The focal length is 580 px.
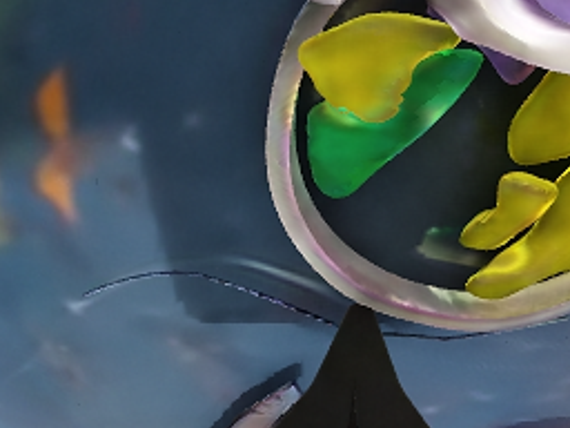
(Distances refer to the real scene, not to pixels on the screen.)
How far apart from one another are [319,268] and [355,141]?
30 millimetres

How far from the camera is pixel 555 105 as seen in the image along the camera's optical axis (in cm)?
8.8

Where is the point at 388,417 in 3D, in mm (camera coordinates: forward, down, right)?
(84, 32, 15)

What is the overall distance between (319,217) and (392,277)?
0.023 meters

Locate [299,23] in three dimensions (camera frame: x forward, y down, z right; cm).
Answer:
(9.2, -3.1, 0.2)

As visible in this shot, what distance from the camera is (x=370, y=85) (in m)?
0.091

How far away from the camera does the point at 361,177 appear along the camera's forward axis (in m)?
0.106

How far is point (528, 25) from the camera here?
0.057 meters

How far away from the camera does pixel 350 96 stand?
0.094 meters

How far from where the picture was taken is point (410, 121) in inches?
3.81

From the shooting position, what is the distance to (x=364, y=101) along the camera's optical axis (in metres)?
0.094

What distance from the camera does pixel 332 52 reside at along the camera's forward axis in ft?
0.290

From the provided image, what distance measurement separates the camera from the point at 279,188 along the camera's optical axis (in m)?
0.108

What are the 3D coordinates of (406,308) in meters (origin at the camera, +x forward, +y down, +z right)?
(0.123, 0.021, 0.026)
